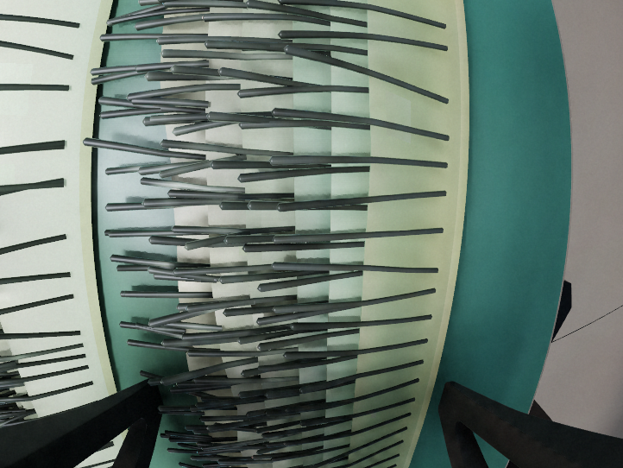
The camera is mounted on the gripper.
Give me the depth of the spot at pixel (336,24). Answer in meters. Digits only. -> 0.062
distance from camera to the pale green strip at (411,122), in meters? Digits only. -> 0.071
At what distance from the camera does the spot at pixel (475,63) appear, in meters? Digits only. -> 0.077
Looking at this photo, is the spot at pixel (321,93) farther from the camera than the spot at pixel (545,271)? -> Nope
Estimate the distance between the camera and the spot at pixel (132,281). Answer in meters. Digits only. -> 0.087
